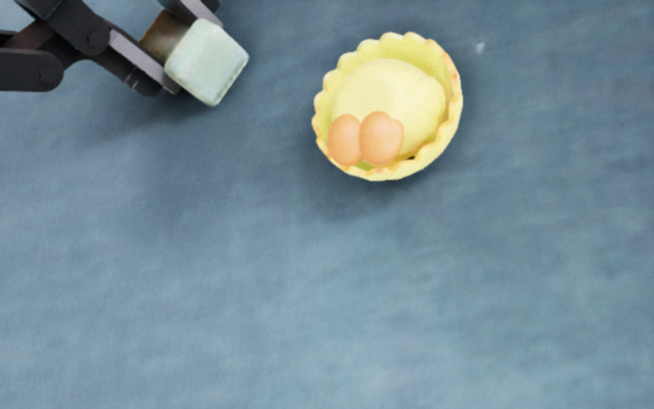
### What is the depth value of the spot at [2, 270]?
305 mm

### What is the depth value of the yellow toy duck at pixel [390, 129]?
211 mm

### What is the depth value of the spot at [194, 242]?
265 mm

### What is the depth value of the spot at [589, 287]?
200 mm

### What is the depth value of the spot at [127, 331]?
265 mm

